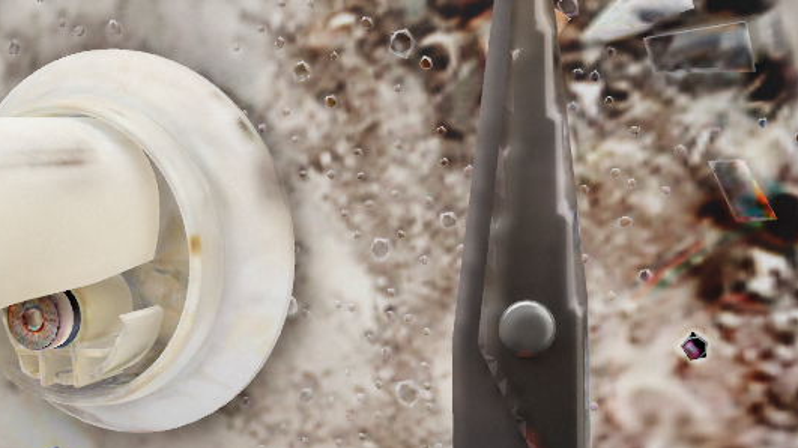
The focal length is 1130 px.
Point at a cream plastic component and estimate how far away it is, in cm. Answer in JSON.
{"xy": [104, 214], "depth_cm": 18.6}
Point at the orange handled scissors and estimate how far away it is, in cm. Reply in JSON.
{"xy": [535, 332], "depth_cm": 11.0}
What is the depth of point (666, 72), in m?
0.182
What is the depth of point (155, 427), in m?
0.215
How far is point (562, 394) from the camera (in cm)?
11.1
